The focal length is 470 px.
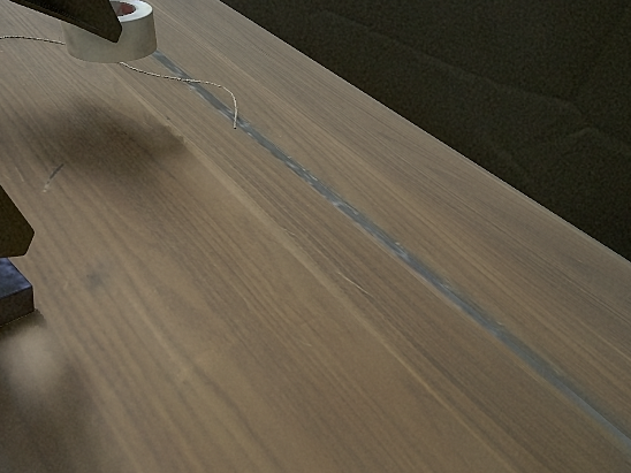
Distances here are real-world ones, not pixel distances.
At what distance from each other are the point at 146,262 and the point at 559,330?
0.989 feet

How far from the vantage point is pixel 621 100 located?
49.3cm

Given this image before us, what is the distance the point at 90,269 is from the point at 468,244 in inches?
12.14

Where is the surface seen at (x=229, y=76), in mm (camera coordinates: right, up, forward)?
(-106, 198, 576)

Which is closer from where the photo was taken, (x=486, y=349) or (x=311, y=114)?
(x=486, y=349)

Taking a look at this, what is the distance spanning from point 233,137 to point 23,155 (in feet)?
0.594

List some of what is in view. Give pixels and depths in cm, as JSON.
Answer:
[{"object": "white tape roll", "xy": [132, 31], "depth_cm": 33.2}]

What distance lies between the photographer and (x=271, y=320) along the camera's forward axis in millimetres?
278

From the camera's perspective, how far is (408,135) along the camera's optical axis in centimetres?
59.8

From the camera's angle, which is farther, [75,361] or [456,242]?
[456,242]

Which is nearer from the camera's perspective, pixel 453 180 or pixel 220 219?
pixel 220 219

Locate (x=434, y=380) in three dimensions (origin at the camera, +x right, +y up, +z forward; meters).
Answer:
(0.071, -0.085, 0.280)

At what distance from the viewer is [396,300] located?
32.9cm

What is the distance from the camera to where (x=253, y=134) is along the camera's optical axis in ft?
1.538

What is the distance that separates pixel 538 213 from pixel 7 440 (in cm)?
51.3

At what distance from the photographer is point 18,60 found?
1.454ft

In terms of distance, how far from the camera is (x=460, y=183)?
1.722ft

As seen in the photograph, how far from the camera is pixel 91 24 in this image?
0.313 meters
